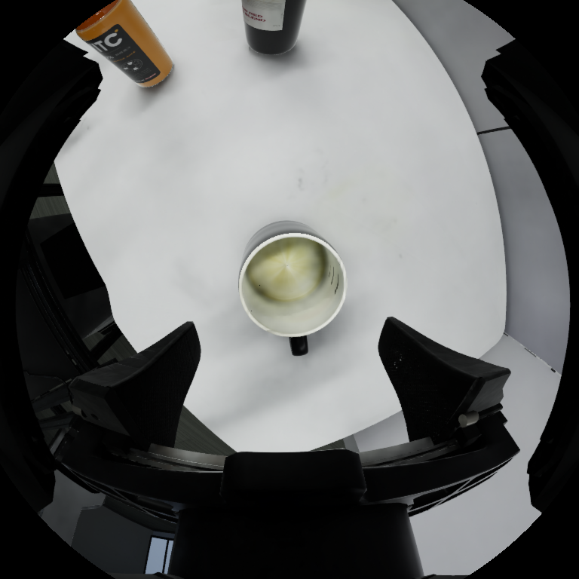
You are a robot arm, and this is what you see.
[request] How much lateral travel brings the tool tip in line with the orange juice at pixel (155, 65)? Tell me briefly.
[reply] Roughly 14.1 centimetres to the left for the orange juice.
[request] whats the distance to the mug from the gripper fingers
Tell me briefly.
[reply] Estimated at 14.2 centimetres.
[request] Does the spot at pixel (296, 252) appear on the left or right relative to the tool tip? Tell me briefly.
[reply] Confirmed: right.
[request] Estimate depth: the orange juice. Tell me briefly.
[reply] Maybe 13.5 centimetres.
[request] I need to line up with the spot at pixel (309, 191). How far sideways? Answer in a sentence.
[reply] I'd say 2.5 centimetres to the right.
[request] Homework: in the wrist camera image, how far above or below the gripper axis is the orange juice? Tell me briefly.
[reply] Approximately 23.9 centimetres up.
[request] left or right of the jaws: the spot at pixel (122, 310)
Tell me briefly.
[reply] Left, judging by the image.
[request] With 6.7 centimetres more along my pointing direction, would I still be short of the spot at pixel (122, 310)? Yes or no?
[reply] Yes.
